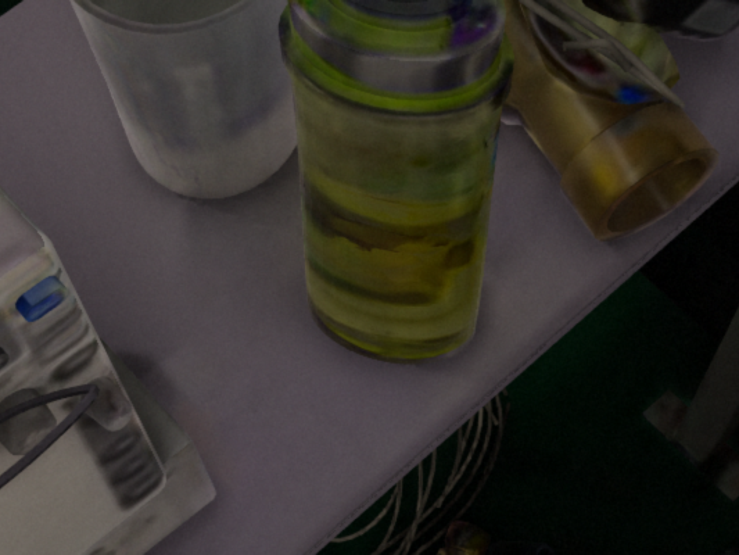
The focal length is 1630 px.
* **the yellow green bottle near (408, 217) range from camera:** 588 mm
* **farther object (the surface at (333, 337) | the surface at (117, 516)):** the surface at (333, 337)
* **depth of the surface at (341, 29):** 504 mm
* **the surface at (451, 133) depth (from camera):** 539 mm
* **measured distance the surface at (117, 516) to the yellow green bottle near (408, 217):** 150 mm
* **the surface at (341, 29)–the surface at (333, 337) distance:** 225 mm
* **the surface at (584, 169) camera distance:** 688 mm
